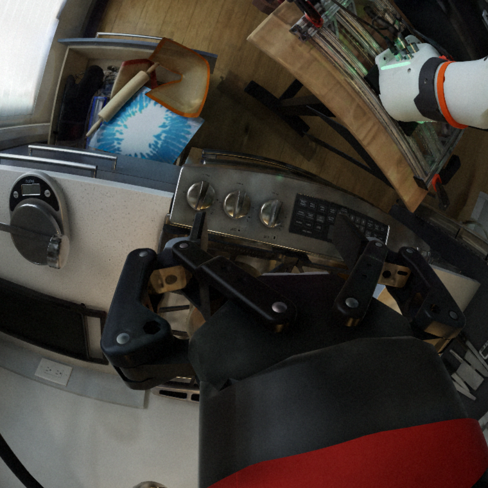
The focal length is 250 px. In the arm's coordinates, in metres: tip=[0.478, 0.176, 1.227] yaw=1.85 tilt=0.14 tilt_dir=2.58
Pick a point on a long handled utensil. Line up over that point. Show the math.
Long handled utensil: at (59, 241)
Going straight down, the gripper lands at: (209, 138)
Offset right in the picture ~ -0.312 m
Offset up in the picture ~ -0.106 m
Picture right, in the arm's axes = (cos(yaw), sin(yaw)) = (cos(1.85), sin(1.85)) = (-0.276, 0.961)
Picture up, in the arm's axes = (-sin(yaw), cos(yaw)) = (-0.961, -0.276)
Move = offset right * picture right + offset up * picture up = -0.312 * (-0.276, 0.961) + (-0.106) * (-0.961, -0.276) = (0.188, -0.271) m
Target = tip + move = (0.478, 0.176) + (0.188, -0.271) = (0.666, -0.095) m
Distance to move = sqrt(0.188**2 + (-0.271)**2) = 0.330 m
Lined up already (within 0.02 m)? 0.330 >= 0.02, so no
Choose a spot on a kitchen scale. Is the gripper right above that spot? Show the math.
Kitchen scale: at (50, 217)
Going straight down, the gripper lands at: (209, 138)
Offset right in the picture ~ -0.354 m
Offset up in the picture ~ -0.073 m
Picture right, in the arm's axes = (cos(yaw), sin(yaw)) = (cos(1.85), sin(1.85)) = (-0.276, 0.961)
Picture up, in the arm's axes = (-sin(yaw), cos(yaw)) = (-0.961, -0.276)
Move = offset right * picture right + offset up * picture up = -0.354 * (-0.276, 0.961) + (-0.073) * (-0.961, -0.276) = (0.168, -0.320) m
Target = tip + move = (0.478, 0.176) + (0.168, -0.320) = (0.646, -0.144) m
Distance to move = sqrt(0.168**2 + (-0.320)**2) = 0.361 m
Lined up (within 0.02 m)? 0.361 >= 0.02, so no
